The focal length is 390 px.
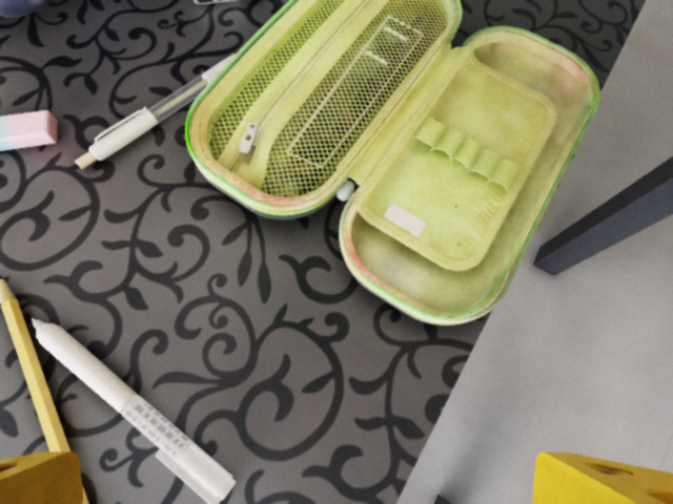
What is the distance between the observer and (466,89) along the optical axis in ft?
0.909

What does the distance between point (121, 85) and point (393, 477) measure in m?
0.307

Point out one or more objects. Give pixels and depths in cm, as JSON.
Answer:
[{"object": "white pen", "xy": [189, 95], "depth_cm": 26.9}, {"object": "pink blue eraser", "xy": [19, 130], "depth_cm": 24.7}, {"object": "green pencil case", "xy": [267, 144], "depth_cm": 23.3}, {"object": "yellow pencil", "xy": [29, 364], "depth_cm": 20.2}, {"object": "slim white cylinder", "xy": [161, 433], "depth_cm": 19.1}]

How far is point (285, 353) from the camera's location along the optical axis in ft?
0.719

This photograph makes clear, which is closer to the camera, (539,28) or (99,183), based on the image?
(99,183)

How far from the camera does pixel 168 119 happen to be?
27.1 centimetres

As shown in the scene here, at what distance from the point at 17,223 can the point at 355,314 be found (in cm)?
21.2

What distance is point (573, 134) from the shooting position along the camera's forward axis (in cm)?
25.7

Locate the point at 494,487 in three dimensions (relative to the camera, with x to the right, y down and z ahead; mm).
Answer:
(236, 352, 584)

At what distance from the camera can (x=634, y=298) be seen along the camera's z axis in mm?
707

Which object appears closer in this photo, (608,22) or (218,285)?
(218,285)

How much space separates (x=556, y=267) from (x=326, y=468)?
627mm

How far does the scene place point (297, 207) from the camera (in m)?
0.218

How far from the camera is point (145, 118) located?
25.7 cm

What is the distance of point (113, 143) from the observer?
0.250 m

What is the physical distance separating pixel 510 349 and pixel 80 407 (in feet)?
2.069

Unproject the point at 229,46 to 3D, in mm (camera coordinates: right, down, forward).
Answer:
(-81, -156, 298)

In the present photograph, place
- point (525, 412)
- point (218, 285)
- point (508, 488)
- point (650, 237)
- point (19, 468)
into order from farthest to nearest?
point (650, 237) > point (525, 412) > point (508, 488) > point (218, 285) > point (19, 468)
